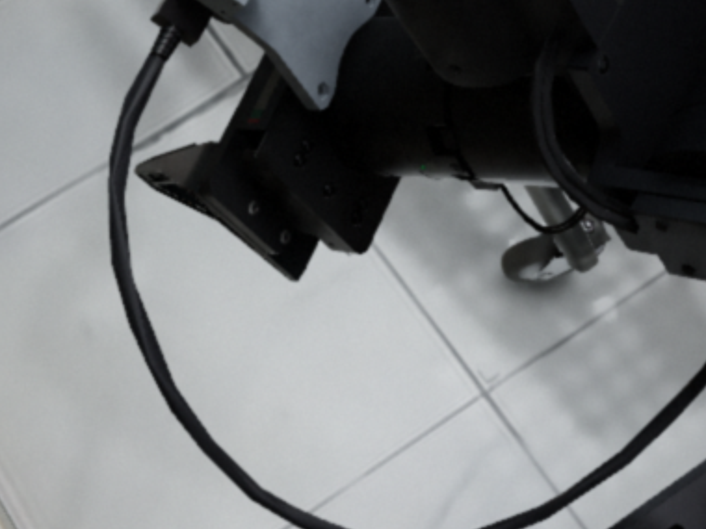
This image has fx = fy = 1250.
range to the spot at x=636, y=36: 35.2 cm
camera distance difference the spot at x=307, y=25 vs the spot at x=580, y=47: 7.3 cm
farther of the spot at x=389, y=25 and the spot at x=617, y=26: the spot at x=389, y=25
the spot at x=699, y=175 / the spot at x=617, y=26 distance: 4.6 cm
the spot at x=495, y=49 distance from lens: 35.4 cm
